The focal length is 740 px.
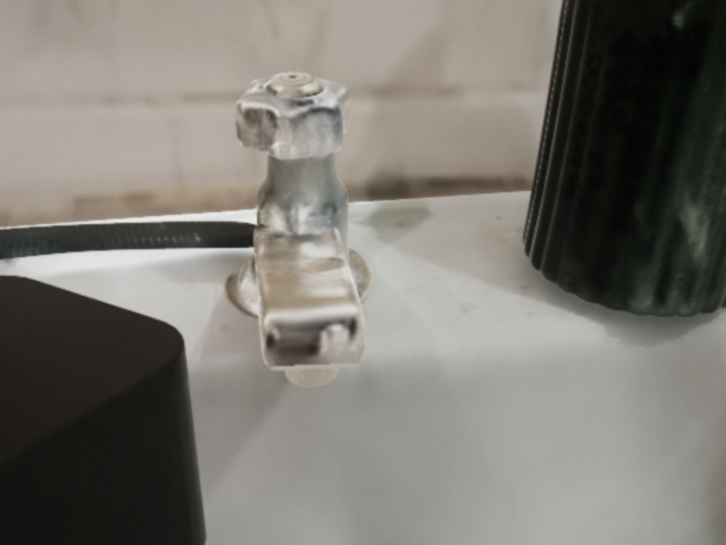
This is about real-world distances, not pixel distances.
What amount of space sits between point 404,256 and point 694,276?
96 mm

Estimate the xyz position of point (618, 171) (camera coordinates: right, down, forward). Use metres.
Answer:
(0.074, -0.029, 0.215)

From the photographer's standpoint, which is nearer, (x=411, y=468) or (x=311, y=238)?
(x=311, y=238)

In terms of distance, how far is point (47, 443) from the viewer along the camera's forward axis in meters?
0.07

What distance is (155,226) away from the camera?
0.896ft

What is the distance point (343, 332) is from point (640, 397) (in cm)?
13.6

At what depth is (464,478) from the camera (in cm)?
26.0

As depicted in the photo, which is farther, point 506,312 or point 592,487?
point 592,487

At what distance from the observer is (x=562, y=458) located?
26.3 cm

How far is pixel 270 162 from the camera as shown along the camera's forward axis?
0.734 feet

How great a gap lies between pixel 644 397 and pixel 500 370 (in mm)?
56

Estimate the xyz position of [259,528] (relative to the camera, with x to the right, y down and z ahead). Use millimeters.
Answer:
(-35, 87, 254)

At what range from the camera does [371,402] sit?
237mm

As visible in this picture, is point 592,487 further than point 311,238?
Yes

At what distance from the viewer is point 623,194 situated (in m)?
0.22

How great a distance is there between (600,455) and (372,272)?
4.07 inches

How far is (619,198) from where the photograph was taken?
21.9 cm

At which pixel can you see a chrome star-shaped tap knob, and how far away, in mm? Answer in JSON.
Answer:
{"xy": [300, 100], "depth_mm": 209}
